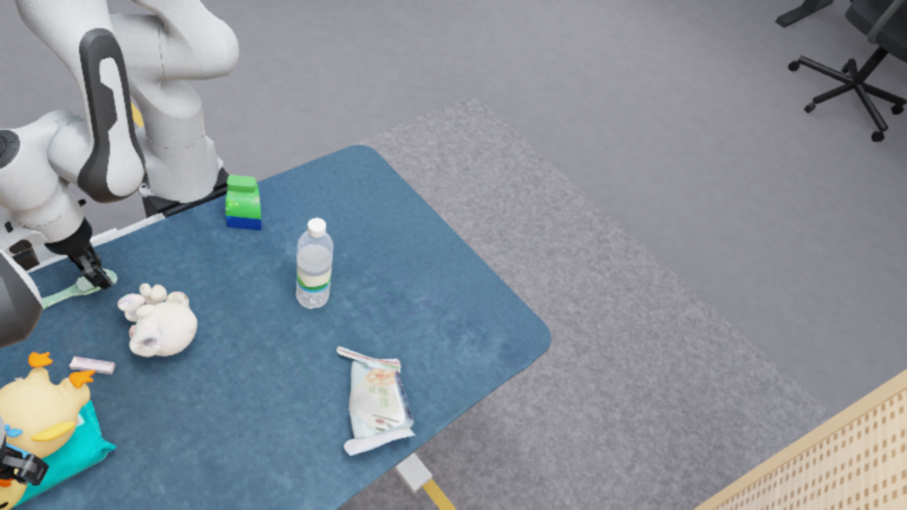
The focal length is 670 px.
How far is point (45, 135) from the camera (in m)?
0.98
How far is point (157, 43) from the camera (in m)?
1.13
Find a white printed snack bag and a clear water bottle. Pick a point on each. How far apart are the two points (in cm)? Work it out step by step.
White printed snack bag: pixel (370, 407), depth ~ 116.9 cm
Clear water bottle: pixel (318, 265), depth ~ 119.0 cm
Gap across the image ~ 26.8 cm
Depth gap = 119.0 - 116.9 = 2.1 cm
Distance = sqrt(gap across the image**2 + depth gap**2) = sqrt(26.8**2 + 2.1**2) = 26.9 cm
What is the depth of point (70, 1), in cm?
87.2
